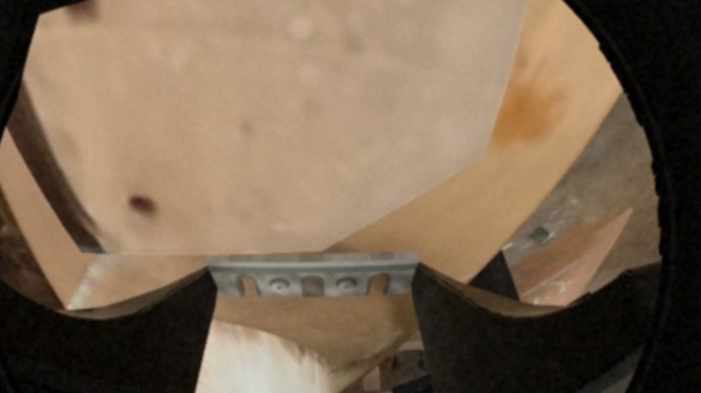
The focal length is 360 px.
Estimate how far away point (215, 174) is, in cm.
6.6
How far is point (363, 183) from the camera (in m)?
0.067
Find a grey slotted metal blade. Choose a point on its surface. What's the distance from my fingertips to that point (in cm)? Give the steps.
Where the fingertips would meet: at (311, 263), depth ≈ 14.4 cm
Grey slotted metal blade: at (280, 271), depth ≈ 14.1 cm
Forward = object depth - fingertip depth = 14.1 - 14.4 = -0.3 cm
Right of the fingertips ≈ -1.3 cm
Down from the fingertips ≈ 0.2 cm
Straight-line distance = sqrt(forward^2 + right^2 + down^2) = sqrt((-0.3)^2 + (-1.3)^2 + 0.2^2) = 1.3 cm
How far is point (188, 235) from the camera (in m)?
0.078
